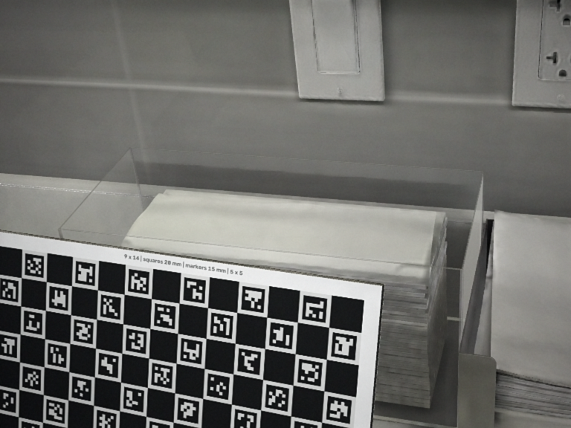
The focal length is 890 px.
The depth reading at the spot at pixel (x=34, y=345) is 0.625 metres.
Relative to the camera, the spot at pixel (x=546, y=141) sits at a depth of 0.691 metres.
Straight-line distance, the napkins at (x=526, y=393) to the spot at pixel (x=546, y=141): 0.202 metres.
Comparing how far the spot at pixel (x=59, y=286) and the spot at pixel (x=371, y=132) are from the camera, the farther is the spot at pixel (x=371, y=132).
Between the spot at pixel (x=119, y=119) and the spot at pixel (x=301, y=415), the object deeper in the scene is the spot at pixel (x=119, y=119).
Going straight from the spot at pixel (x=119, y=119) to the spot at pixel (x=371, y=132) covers 0.230 metres.
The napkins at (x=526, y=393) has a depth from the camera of 0.603 metres.
